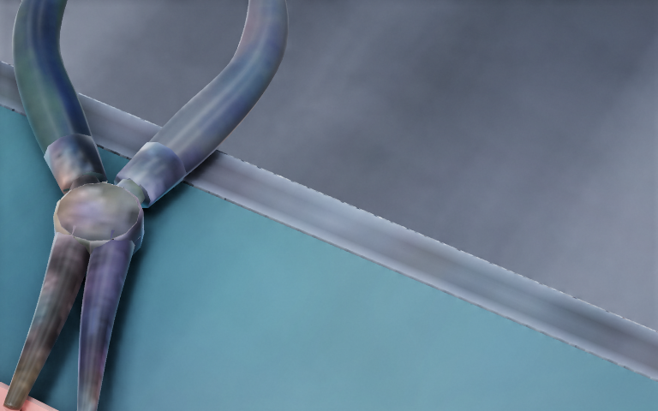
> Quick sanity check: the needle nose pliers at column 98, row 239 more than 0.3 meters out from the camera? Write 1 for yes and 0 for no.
1
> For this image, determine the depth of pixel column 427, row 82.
About 1.47 meters
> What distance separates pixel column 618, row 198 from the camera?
About 1.40 meters
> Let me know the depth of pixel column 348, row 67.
About 1.48 meters
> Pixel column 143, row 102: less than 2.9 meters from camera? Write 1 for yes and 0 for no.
1
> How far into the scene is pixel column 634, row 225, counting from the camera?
About 1.39 meters
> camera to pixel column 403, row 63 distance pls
About 1.49 meters
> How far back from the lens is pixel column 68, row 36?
About 1.50 meters
